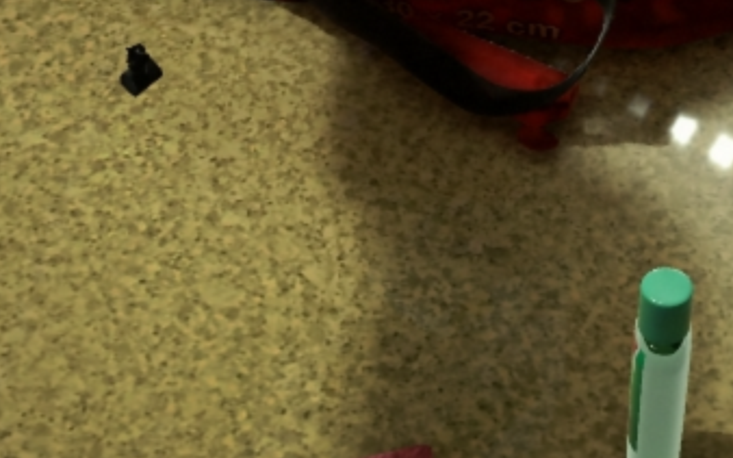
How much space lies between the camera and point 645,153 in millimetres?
1286

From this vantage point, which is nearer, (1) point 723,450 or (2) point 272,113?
(1) point 723,450

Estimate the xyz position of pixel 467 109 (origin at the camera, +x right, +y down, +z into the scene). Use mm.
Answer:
(51, -60, 1288)

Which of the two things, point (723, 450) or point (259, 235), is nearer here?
point (723, 450)

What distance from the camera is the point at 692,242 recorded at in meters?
1.244

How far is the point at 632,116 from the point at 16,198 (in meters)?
0.314

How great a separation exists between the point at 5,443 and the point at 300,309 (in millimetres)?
155

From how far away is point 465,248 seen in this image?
124.4 cm

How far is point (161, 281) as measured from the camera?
123.2 centimetres

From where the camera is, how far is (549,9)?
1.317m

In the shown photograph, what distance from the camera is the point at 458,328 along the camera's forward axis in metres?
1.209

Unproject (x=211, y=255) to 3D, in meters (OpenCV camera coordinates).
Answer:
(-0.075, 0.013, 1.243)

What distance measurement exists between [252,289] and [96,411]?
10.1cm

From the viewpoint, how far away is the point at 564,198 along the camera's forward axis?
1.265 meters

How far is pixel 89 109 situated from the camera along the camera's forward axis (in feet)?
4.307

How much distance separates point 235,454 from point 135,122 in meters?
0.222

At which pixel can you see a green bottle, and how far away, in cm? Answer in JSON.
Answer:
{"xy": [662, 439], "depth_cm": 111.6}
